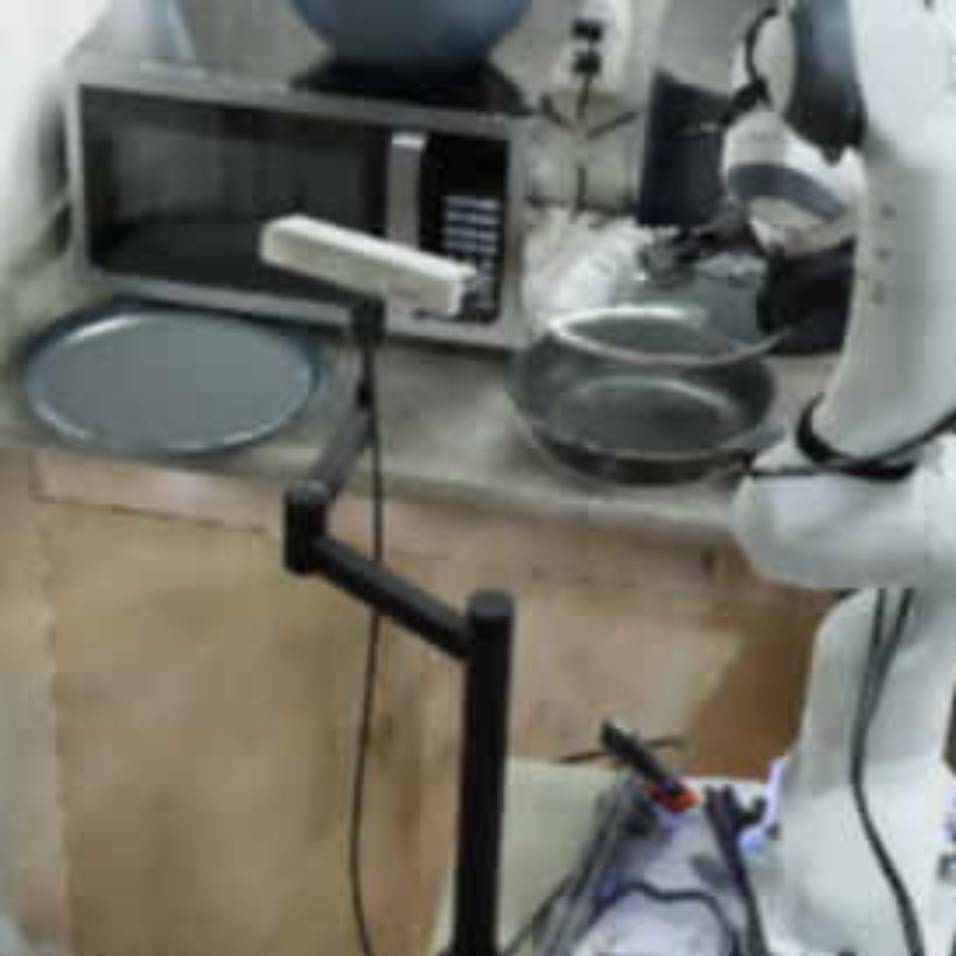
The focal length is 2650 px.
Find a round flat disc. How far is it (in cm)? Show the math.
Position in the image: (201, 397)
Opposite edges: (18, 360), (318, 401)
Apparent size = √((318 - 18)² + (401 - 360)²) = 303 px
Real size ≈ 31.3 cm
Depth = focal length · real size / apparent size = 2650 · 31.3 / 303 = 273.7 cm
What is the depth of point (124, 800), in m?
2.923
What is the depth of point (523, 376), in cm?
264.3
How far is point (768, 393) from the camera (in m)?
2.622
